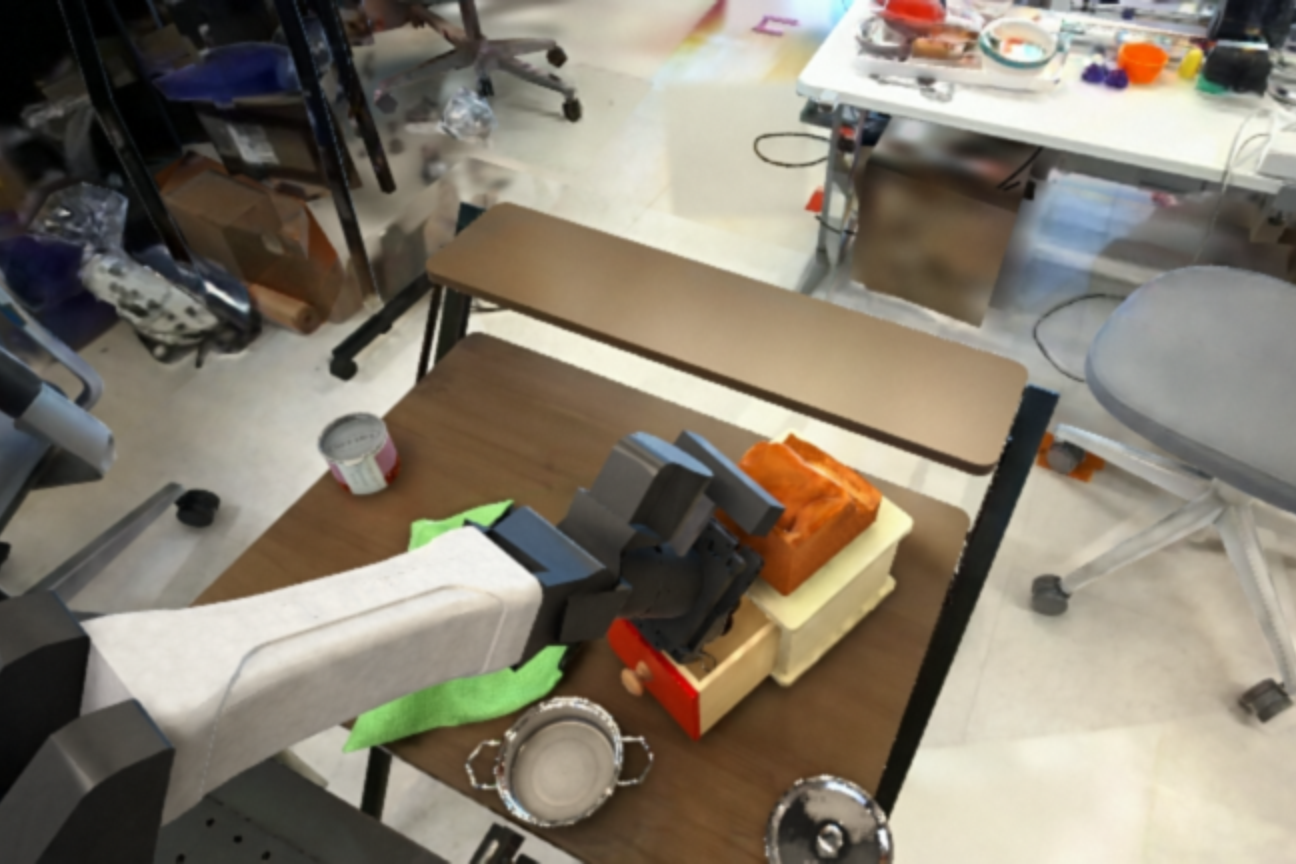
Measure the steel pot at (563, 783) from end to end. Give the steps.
Real size: about 10.1 cm
Endpoints: (524, 712), (594, 813)
Apparent size = sqrt((594 - 524)^2 + (813 - 712)^2) = 123 px
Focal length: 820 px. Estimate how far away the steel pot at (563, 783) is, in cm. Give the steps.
Depth = focal length * real size / apparent size = 820 * 10.1 / 123 = 67.3 cm
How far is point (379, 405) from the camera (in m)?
1.866
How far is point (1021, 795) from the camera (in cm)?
133.7
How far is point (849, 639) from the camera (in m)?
0.742
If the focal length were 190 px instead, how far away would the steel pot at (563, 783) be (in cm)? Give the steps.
Depth = focal length * real size / apparent size = 190 * 10.1 / 123 = 15.6 cm
